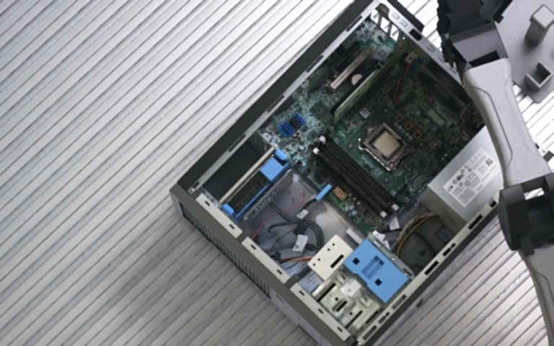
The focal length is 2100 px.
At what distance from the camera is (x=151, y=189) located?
10.463 feet

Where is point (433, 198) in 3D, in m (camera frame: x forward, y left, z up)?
(3.071, -0.228, -0.037)

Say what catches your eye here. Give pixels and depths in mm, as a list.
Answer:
- graphics card (348, 102): 3114 mm
- ram stick (363, 195): 3136 mm
- processor (379, 143): 3170 mm

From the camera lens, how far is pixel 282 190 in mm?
3149

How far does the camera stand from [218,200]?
317.2 cm

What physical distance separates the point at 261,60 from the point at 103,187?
311 mm

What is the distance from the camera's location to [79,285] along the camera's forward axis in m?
3.164

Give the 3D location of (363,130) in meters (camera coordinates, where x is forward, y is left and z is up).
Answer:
(3.181, -0.131, 0.064)

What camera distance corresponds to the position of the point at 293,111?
3.186 m

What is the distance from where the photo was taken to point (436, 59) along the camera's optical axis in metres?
3.045

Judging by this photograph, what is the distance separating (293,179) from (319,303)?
0.259m

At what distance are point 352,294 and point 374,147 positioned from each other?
0.279 m

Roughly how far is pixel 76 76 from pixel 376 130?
46.7 centimetres

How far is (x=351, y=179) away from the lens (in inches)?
124.44

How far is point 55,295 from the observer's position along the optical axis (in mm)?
3162
